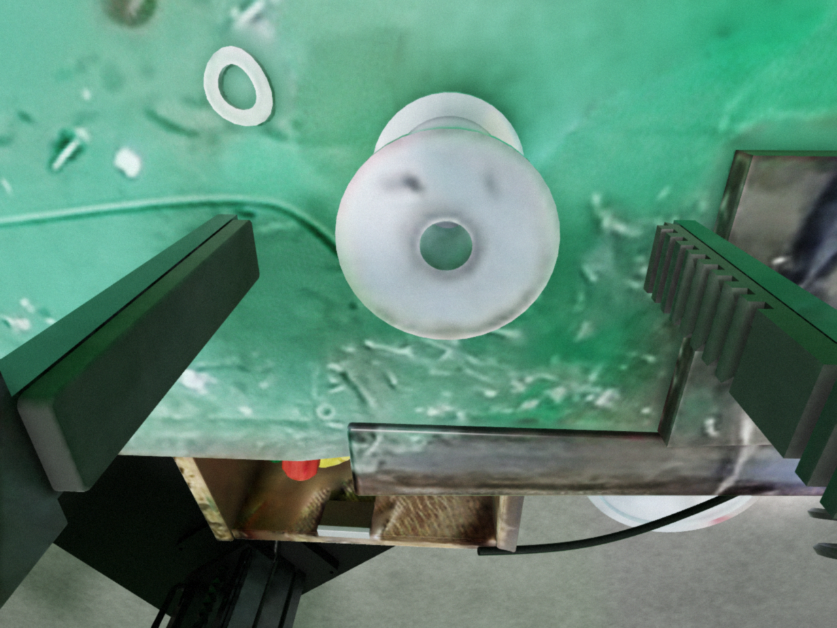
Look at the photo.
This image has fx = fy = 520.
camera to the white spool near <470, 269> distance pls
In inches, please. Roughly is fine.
approximately 4 inches
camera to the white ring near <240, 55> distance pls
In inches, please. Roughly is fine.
approximately 5 inches
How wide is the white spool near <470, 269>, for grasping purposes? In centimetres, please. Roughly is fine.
approximately 4 centimetres
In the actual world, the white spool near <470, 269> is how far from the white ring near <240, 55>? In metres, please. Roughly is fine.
approximately 0.08 metres
